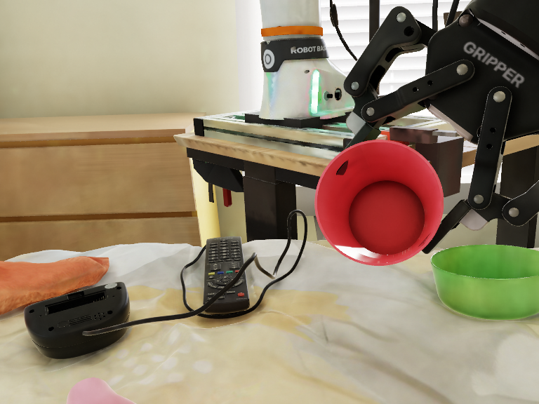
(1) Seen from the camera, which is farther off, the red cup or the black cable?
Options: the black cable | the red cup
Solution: the black cable
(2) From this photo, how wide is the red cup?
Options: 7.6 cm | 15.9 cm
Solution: 7.6 cm
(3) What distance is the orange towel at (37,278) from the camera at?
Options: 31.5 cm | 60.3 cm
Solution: 60.3 cm
